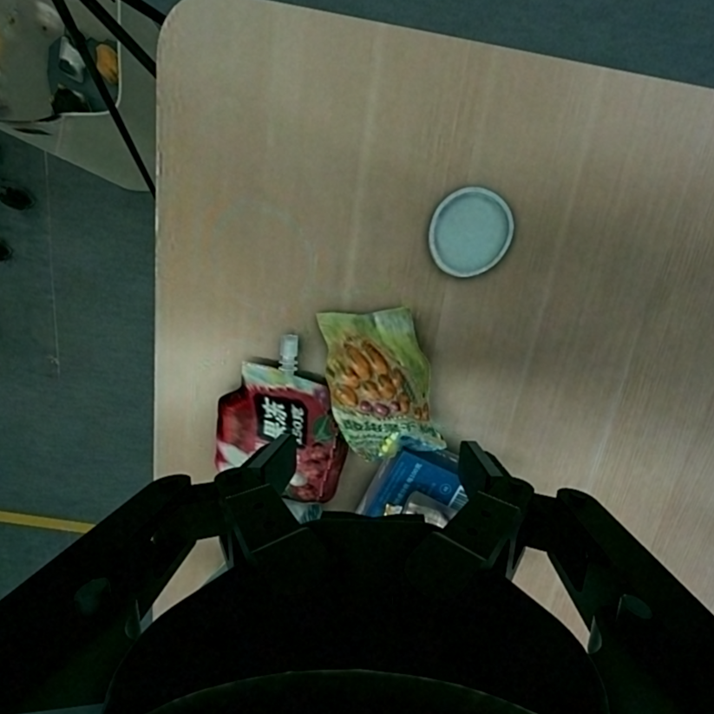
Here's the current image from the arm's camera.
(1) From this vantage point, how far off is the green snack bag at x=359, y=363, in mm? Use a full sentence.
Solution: The z-distance from the camera to the green snack bag at x=359, y=363 is 233 mm.
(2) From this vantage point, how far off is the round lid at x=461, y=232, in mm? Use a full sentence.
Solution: The z-distance from the camera to the round lid at x=461, y=232 is 240 mm.
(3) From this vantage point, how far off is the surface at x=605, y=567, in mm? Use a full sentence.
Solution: The z-distance from the camera to the surface at x=605, y=567 is 56 mm.
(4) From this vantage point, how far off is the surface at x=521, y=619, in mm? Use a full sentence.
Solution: The z-distance from the camera to the surface at x=521, y=619 is 45 mm.
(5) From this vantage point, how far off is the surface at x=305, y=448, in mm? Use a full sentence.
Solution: The z-distance from the camera to the surface at x=305, y=448 is 243 mm.
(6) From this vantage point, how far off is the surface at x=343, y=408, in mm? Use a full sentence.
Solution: The z-distance from the camera to the surface at x=343, y=408 is 230 mm.
